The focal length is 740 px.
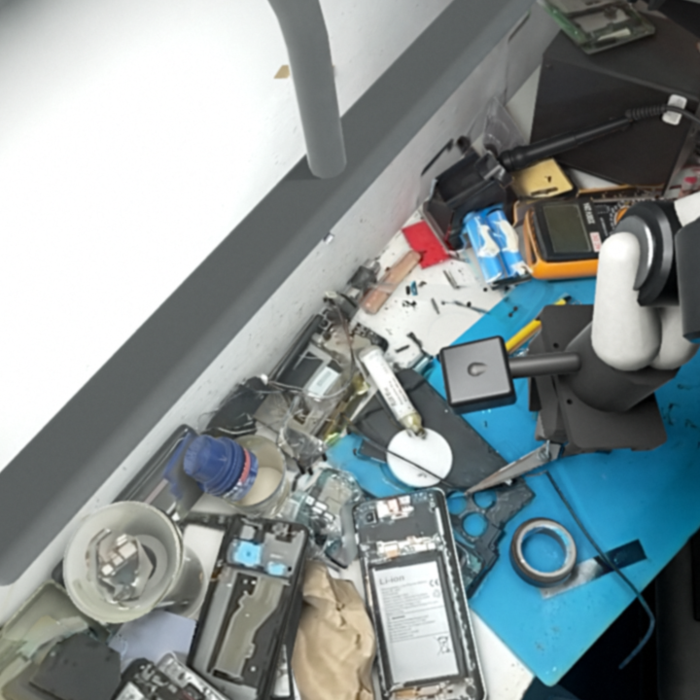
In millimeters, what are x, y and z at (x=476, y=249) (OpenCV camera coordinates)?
(127, -101, 749)

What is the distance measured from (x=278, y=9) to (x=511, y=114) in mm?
741

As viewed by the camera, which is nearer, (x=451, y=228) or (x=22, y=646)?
(x=22, y=646)

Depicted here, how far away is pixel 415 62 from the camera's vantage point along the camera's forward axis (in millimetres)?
258

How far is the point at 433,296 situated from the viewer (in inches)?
29.66

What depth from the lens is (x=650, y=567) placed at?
60.4 centimetres

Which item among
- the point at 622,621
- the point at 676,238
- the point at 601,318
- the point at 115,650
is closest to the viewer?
the point at 676,238

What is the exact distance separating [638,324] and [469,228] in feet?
1.17

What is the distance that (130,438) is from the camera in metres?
0.20

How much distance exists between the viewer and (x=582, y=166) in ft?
2.65

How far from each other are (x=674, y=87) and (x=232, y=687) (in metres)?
0.63

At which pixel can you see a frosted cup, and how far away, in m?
(138,515), 0.536 m

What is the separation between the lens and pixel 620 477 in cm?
63.5

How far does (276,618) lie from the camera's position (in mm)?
557

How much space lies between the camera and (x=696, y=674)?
104.8 cm

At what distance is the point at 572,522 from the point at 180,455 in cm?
33.3

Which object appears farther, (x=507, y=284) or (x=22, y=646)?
(x=507, y=284)

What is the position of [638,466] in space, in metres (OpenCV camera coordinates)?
(0.245, 0.099, 0.639)
